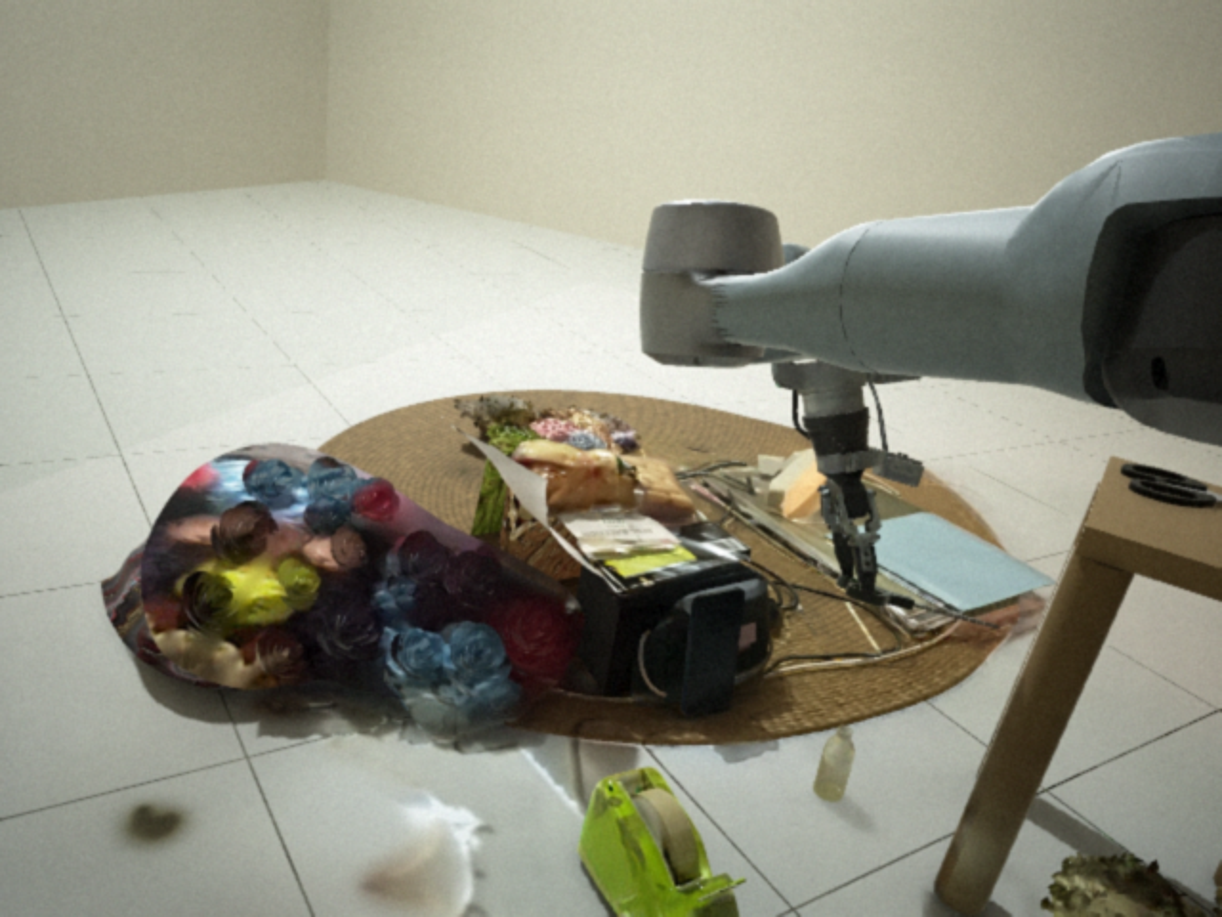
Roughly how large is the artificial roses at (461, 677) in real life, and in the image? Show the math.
True size ≈ 15.2 cm
Edge pixels: (389, 688), (509, 671)
Apparent size = √((509 − 389)² + (688 − 671)²) = 121 px
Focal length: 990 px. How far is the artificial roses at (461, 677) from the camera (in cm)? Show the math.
Distance from the camera = focal length × true size ÷ apparent size = 990 × 15.2 ÷ 121 = 124.4 cm
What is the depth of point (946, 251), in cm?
49.6
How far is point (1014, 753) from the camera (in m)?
0.97
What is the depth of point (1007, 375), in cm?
49.2
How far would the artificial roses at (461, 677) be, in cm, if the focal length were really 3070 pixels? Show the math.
Distance from the camera = focal length × true size ÷ apparent size = 3070 × 15.2 ÷ 121 = 385.7 cm
